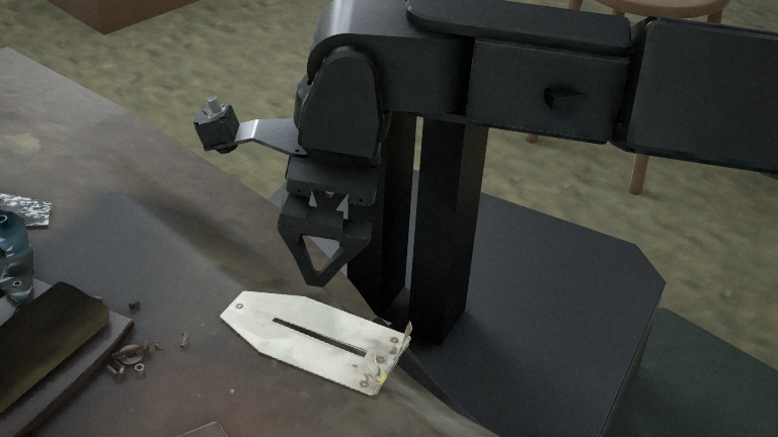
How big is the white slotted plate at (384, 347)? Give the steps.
Actual span ≈ 16.8 cm
Edge pixels: (219, 317), (397, 360)
Span in the image = √((397 - 219)² + (360 - 317)²) = 183 px
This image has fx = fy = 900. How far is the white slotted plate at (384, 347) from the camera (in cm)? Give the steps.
Depth = focal length × actual span / span in the image = 900 × 16.8 / 183 = 82.6 cm
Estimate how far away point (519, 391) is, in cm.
114.0
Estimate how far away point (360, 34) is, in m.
0.592
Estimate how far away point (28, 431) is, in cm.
71.6
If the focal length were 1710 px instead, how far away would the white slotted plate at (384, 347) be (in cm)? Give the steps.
Depth = focal length × actual span / span in the image = 1710 × 16.8 / 183 = 157.0 cm
